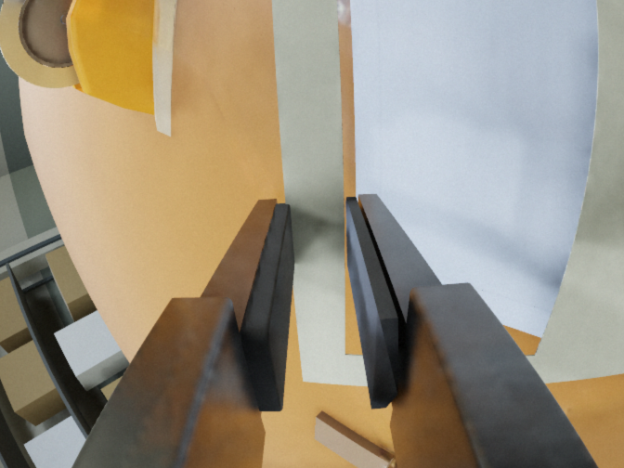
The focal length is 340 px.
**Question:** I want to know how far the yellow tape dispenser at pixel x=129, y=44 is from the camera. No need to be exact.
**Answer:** 8 in

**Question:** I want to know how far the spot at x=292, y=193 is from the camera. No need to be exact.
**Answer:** 3 in

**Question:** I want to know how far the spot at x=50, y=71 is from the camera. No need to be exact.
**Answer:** 7 in

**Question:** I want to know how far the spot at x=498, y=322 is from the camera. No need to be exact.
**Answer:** 1 in

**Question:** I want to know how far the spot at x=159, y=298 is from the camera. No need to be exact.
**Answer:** 17 in

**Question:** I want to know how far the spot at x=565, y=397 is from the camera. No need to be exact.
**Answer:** 5 in

